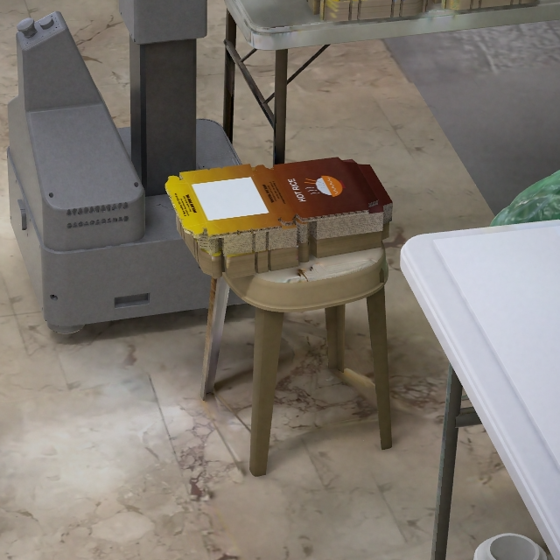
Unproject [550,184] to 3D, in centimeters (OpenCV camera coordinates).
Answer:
(56.0, -19.8, 466.1)

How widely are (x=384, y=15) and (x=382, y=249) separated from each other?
1.633ft

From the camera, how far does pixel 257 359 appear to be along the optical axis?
14.326ft

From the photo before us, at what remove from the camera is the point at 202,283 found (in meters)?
4.842

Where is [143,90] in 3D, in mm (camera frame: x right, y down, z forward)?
(-290, -401, 4771)

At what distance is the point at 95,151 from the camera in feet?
15.498

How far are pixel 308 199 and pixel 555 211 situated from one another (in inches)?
22.41

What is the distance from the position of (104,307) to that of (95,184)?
0.925ft

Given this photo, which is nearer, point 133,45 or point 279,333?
point 279,333

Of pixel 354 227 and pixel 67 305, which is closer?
pixel 354 227

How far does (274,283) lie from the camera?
4.272 meters

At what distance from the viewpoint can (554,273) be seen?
3.741 meters

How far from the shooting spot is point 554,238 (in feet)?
12.579

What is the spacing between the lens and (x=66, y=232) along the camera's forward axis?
15.372 ft

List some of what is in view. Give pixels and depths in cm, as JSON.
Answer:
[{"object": "beige plastic stool", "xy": [335, 279], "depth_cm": 429.1}, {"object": "flattened cartons", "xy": [221, 206], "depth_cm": 429.8}]

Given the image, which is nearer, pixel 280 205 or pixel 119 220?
pixel 280 205

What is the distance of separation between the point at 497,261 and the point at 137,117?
4.279ft

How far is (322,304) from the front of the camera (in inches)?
169.30
